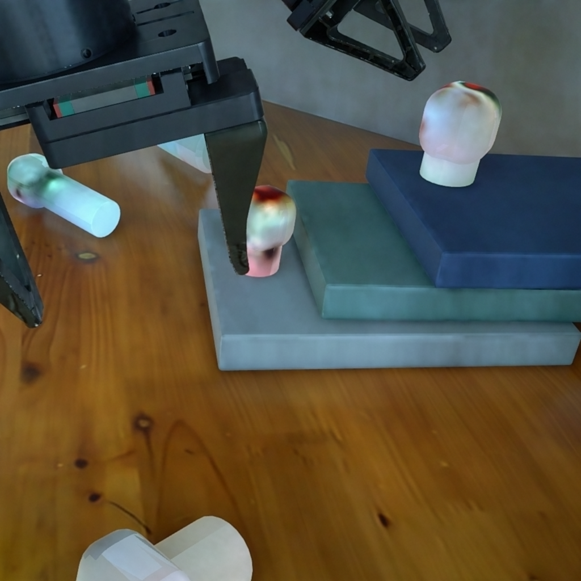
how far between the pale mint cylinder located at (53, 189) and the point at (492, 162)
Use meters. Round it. 0.34 m
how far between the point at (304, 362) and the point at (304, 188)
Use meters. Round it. 0.17 m
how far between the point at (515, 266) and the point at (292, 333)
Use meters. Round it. 0.14 m
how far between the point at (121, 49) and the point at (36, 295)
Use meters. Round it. 0.11 m
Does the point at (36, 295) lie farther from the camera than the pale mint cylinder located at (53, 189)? no
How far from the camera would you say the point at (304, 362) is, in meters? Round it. 0.47 m
